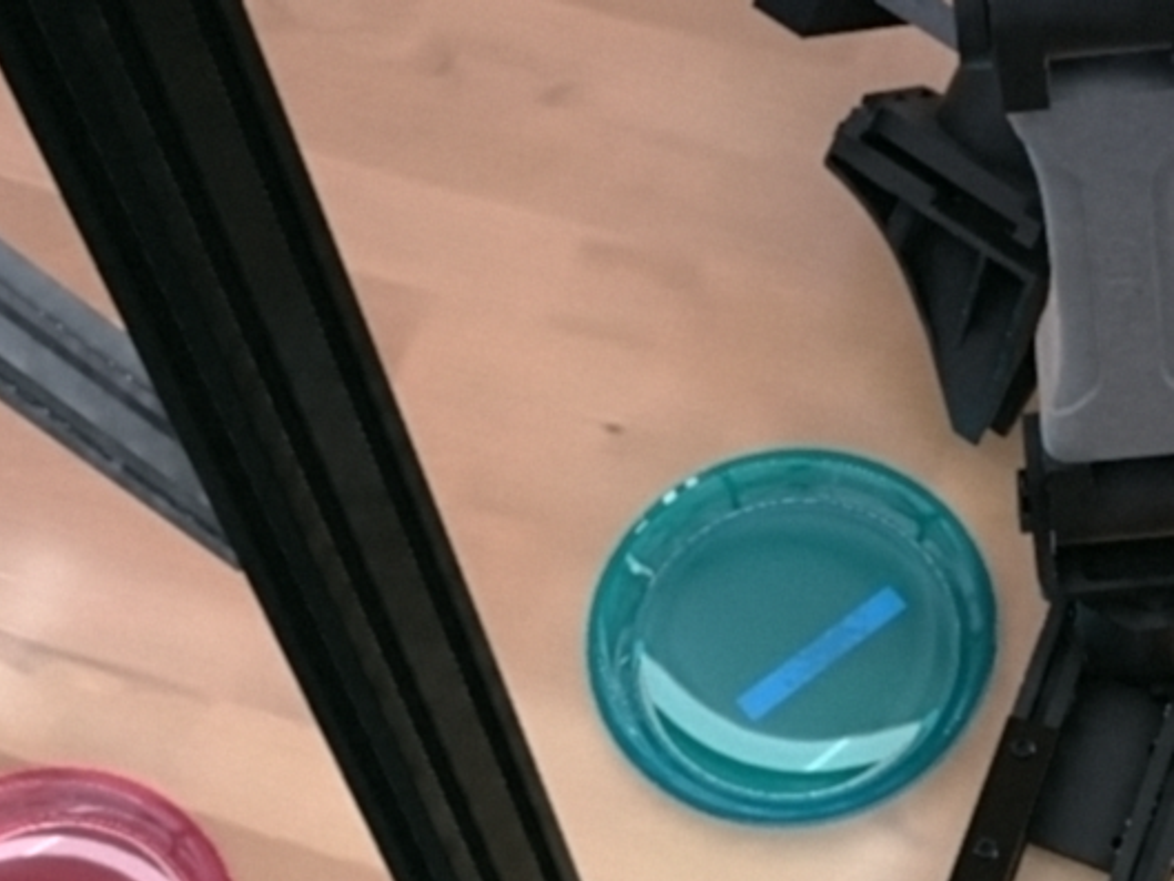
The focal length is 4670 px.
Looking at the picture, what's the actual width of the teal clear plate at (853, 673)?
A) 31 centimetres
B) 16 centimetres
B) 16 centimetres
